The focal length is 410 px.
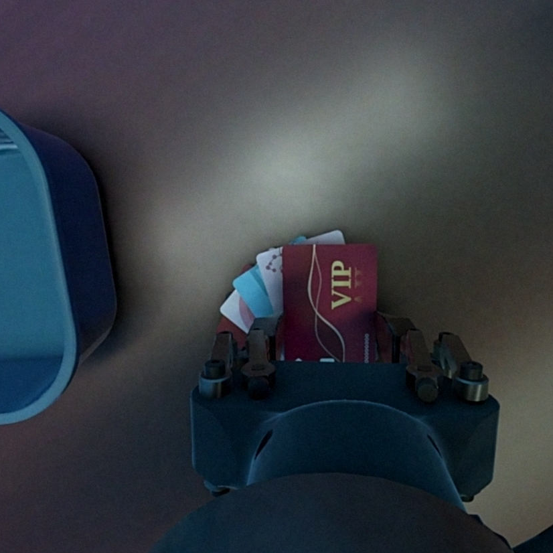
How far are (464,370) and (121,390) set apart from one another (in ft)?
0.79

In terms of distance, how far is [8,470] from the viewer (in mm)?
314

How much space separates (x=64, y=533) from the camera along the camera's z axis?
1.056 ft

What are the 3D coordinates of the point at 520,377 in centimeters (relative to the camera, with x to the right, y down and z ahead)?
(15.9, 6.5, 26.1)

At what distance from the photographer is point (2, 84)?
0.834 ft

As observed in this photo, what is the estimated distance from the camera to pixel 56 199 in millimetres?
201

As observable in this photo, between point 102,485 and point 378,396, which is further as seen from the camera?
point 102,485

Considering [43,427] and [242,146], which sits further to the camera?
[43,427]

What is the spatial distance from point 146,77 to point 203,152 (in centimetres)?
5.5

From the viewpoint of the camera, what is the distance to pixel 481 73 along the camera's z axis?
0.22 meters

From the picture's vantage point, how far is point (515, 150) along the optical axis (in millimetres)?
232

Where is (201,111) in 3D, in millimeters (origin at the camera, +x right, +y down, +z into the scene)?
(-45, -100, 245)

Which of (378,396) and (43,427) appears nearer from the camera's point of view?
(378,396)

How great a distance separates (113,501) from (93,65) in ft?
0.97

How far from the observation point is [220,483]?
0.393 feet

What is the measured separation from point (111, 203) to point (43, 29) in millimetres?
108

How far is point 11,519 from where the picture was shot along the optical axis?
32.3cm
